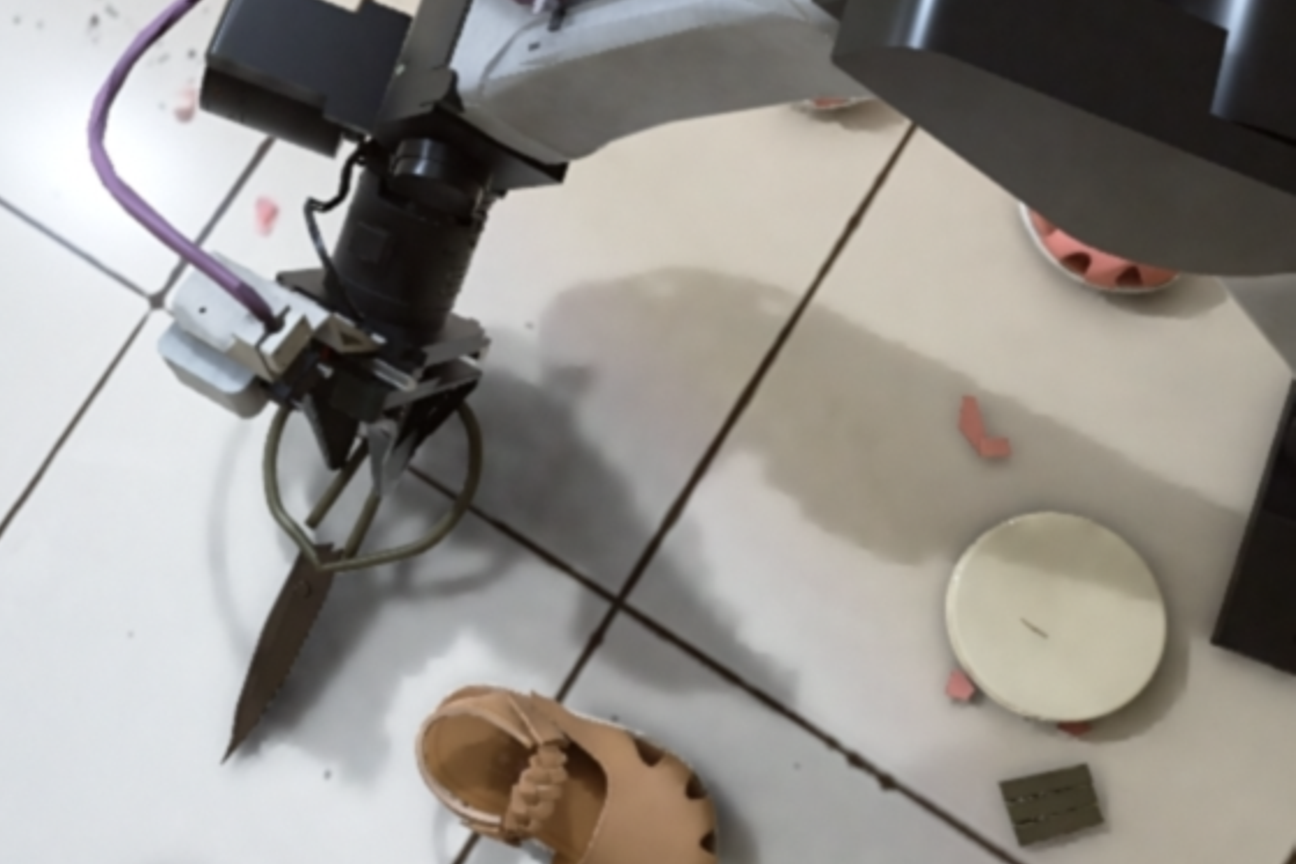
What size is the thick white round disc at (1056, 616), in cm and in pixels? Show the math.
Physical size ≈ 9.3 cm
Edge pixels: (983, 691), (1128, 545)
Size in the image = √((1128 − 983)² + (691 − 545)²) = 206 px
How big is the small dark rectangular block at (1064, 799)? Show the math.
Physical size ≈ 3.9 cm
Edge pixels: (1008, 814), (1096, 792)
Size in the image = √((1096 − 1008)² + (814 − 792)²) = 91 px
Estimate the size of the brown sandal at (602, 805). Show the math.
Physical size ≈ 14.3 cm
Edge pixels: (426, 718), (718, 863)
Size in the image = √((718 − 426)² + (863 − 718)²) = 326 px
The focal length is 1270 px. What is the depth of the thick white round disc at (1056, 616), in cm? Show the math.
Depth = focal length × physical size / size in the image = 1270 × 9.3 / 206 = 57.3 cm
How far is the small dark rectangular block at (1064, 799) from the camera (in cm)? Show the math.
Depth = focal length × physical size / size in the image = 1270 × 3.9 / 91 = 54.4 cm
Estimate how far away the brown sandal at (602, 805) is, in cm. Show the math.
Depth = focal length × physical size / size in the image = 1270 × 14.3 / 326 = 55.7 cm
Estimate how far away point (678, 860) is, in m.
0.552
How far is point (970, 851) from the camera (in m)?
0.568
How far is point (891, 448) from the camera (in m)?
0.617
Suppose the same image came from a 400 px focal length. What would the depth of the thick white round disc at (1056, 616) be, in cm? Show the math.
Depth = focal length × physical size / size in the image = 400 × 9.3 / 206 = 18.1 cm
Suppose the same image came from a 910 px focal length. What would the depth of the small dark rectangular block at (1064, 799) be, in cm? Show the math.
Depth = focal length × physical size / size in the image = 910 × 3.9 / 91 = 39.0 cm
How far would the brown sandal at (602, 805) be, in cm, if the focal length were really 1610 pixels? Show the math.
Depth = focal length × physical size / size in the image = 1610 × 14.3 / 326 = 70.6 cm
